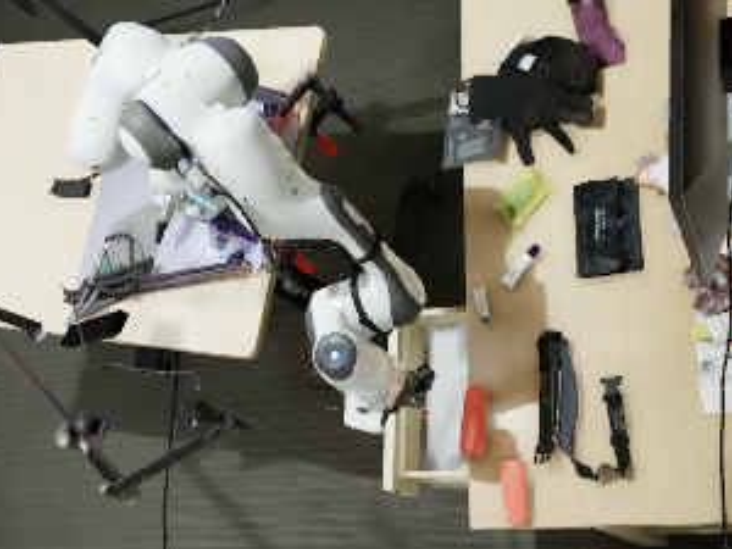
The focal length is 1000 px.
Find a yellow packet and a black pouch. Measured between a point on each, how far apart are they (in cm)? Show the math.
Yellow packet: at (530, 189), depth ≈ 174.4 cm
Black pouch: at (596, 225), depth ≈ 167.5 cm
Offset across the image ≈ 12.1 cm
Depth offset = 174.4 - 167.5 = 6.9 cm
Straight-line distance = √(offset across the image² + depth offset²) = √(12.1² + 6.9²) = 13.9 cm
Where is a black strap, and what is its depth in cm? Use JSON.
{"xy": [562, 428], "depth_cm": 163.7}
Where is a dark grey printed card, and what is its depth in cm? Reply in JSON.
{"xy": [472, 142], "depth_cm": 182.9}
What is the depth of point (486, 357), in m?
1.740
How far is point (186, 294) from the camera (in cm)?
200.4
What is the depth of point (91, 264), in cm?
212.7
